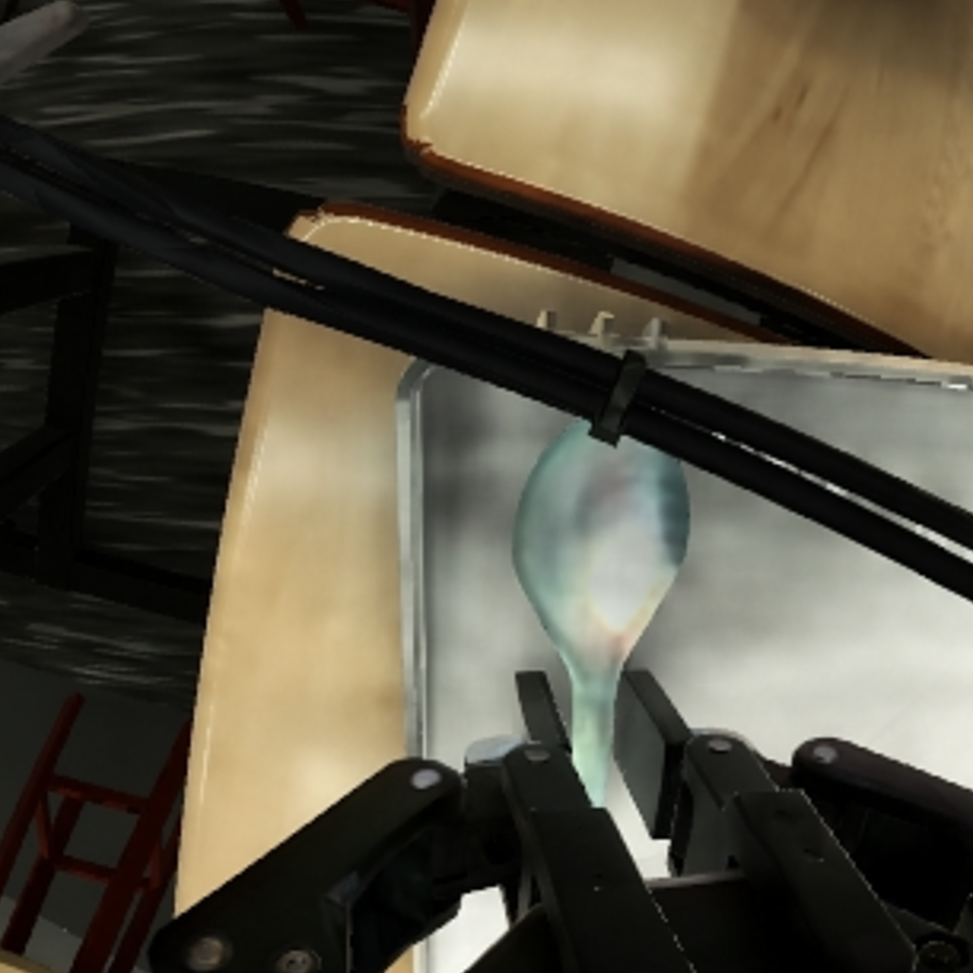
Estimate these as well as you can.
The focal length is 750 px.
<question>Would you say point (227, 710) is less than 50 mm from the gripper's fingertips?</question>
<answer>No.</answer>
